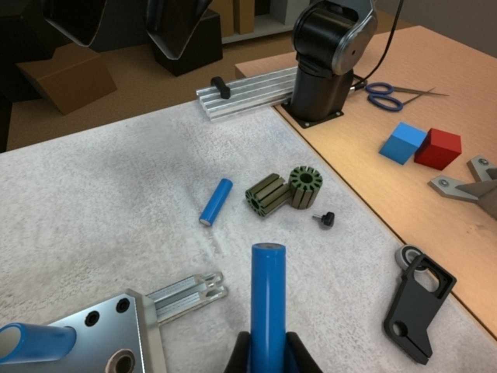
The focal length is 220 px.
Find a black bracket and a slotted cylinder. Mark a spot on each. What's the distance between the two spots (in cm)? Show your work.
Black bracket: pixel (408, 297), depth ~ 22.1 cm
Slotted cylinder: pixel (309, 190), depth ~ 26.1 cm
Offset in the image plane ~ 13.5 cm
Depth offset = 26.1 - 22.1 = 4.0 cm
Distance = sqrt(offset in the image plane**2 + depth offset**2) = sqrt(13.5**2 + 4.0**2) = 14.1 cm
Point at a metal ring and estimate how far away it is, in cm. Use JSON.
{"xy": [404, 260], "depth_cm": 24.9}
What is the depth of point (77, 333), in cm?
15.9
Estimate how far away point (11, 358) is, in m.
0.117
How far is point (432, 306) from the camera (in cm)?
21.7
